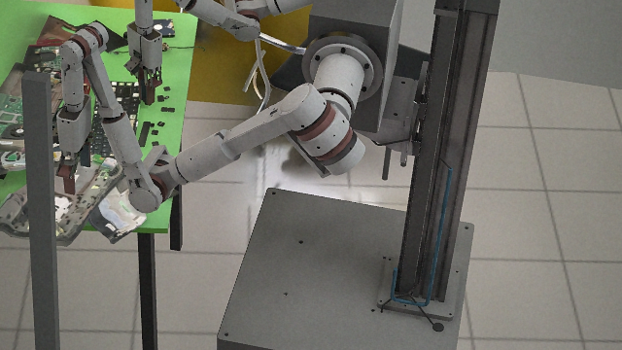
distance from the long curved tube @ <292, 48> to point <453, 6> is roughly 0.88 meters
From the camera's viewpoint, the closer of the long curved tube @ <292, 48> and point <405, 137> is point <405, 137>.
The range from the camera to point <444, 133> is 2.78 meters.
